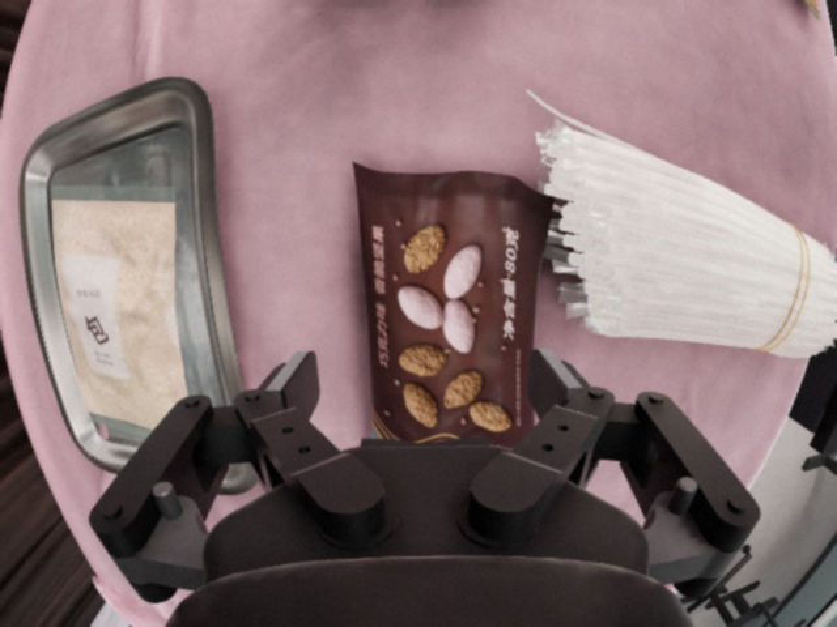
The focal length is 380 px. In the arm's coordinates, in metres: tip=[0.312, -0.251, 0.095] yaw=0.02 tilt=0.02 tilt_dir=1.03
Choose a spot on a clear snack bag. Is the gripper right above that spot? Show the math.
Clear snack bag: pixel (130, 226)
Going straight down, the gripper lands at: (423, 353)
Offset right in the picture ≈ -0.162 m
Offset up in the picture ≈ 0.066 m
Picture right, in the arm's axes = (cos(yaw), sin(yaw)) = (cos(0.02), sin(0.02)) = (1.000, 0.020)
Picture up, in the arm's axes = (-sin(yaw), cos(yaw)) = (-0.020, 1.000)
Move = offset right × picture right + offset up × picture up = -0.162 × (1.000, 0.020) + 0.066 × (-0.020, 1.000) = (-0.163, 0.063) m
Goal = tip + move = (0.312, -0.251) + (-0.163, 0.063) = (0.149, -0.188) m
Length of the move = √((-0.163)² + 0.063²) = 0.175 m
Lined up (within 0.02 m)? 0.175 ≥ 0.02, so no
